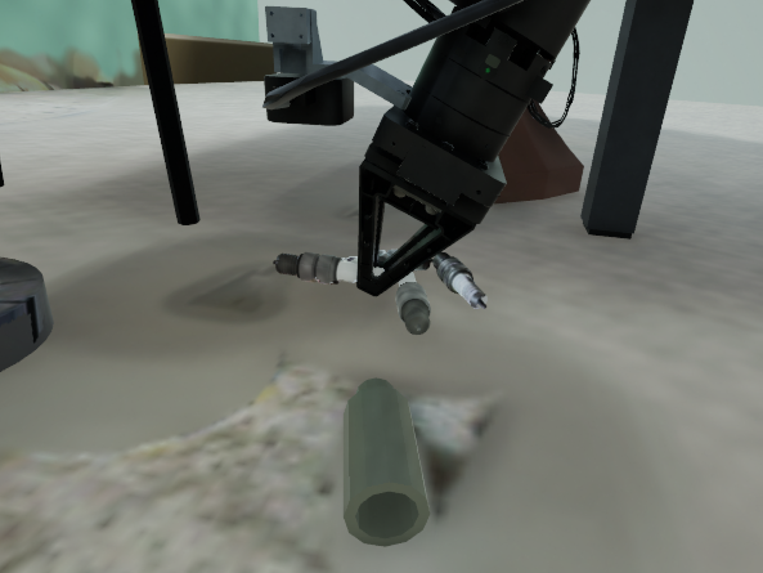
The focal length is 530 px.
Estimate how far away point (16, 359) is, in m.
0.24
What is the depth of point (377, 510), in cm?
17.0
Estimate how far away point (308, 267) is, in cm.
32.1
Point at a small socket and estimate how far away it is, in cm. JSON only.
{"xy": [378, 464], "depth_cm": 15.9}
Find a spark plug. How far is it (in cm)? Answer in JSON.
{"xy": [327, 269], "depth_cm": 31.9}
